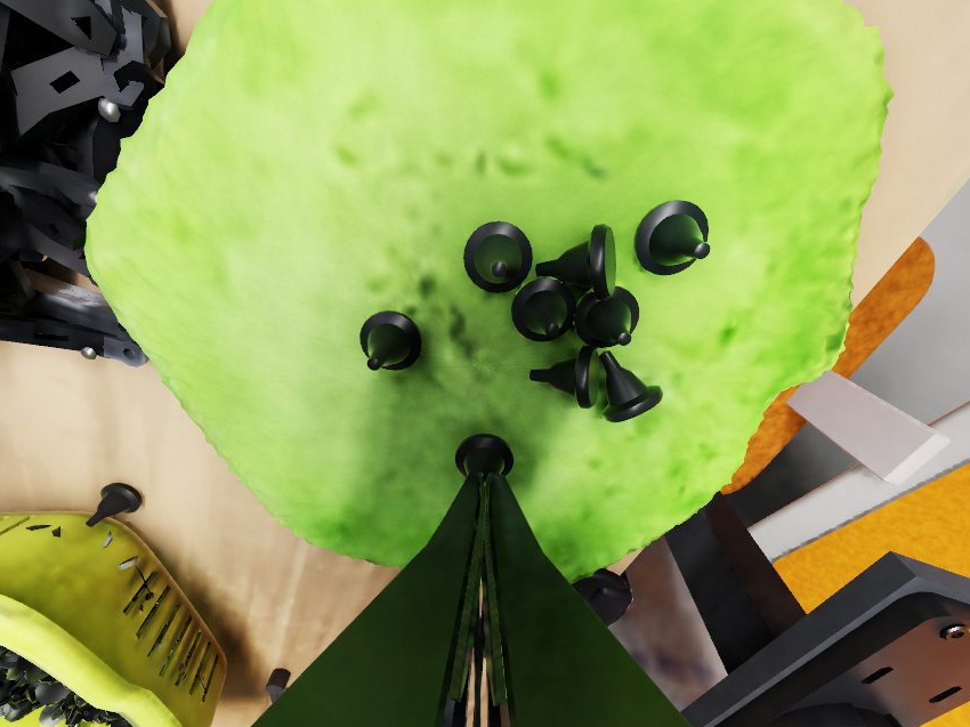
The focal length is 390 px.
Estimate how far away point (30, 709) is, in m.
0.214
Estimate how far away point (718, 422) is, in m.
0.110
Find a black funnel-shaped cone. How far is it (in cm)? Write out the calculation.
Pixel: (492, 261)
Opposite edges: (482, 288), (514, 224)
Apparent span = √((514 − 482)² + (288 − 224)²) = 72 px
Actual span ≈ 1.5 cm
Depth = focal length × actual span / apparent span = 390 × 1.5 / 72 = 8.1 cm
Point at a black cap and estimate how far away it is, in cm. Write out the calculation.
Pixel: (490, 445)
Opposite edges: (455, 458), (513, 458)
Apparent span = 513 − 455 = 58 px
Actual span ≈ 1.5 cm
Depth = focal length × actual span / apparent span = 390 × 1.5 / 58 = 10.1 cm
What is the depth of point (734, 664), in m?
0.232
